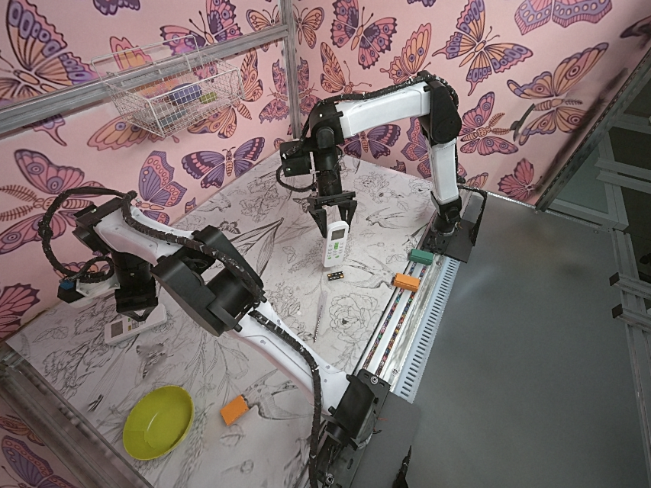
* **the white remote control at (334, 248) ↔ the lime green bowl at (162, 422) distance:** 19.3in
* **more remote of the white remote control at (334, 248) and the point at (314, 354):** the white remote control at (334, 248)
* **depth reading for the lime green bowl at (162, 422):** 21.3in
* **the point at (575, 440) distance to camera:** 19.6in
